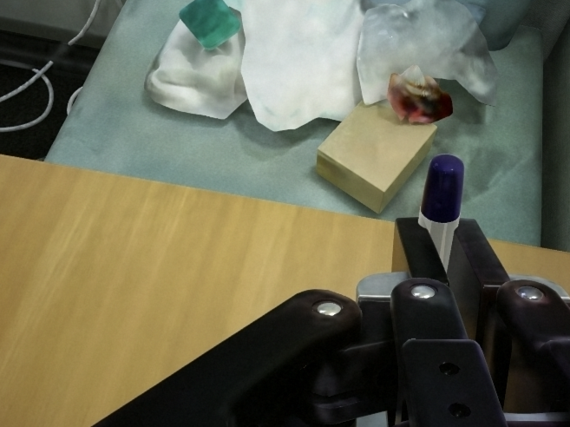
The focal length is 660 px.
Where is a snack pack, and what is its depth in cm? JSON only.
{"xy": [429, 104], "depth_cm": 77.2}
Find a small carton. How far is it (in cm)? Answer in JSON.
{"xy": [363, 148], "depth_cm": 77.1}
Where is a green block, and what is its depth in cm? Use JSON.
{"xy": [204, 14], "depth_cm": 79.6}
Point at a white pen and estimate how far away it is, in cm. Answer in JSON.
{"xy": [444, 211], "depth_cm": 15.5}
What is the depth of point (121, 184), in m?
0.450
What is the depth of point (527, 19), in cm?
100.8
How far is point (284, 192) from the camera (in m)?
0.812
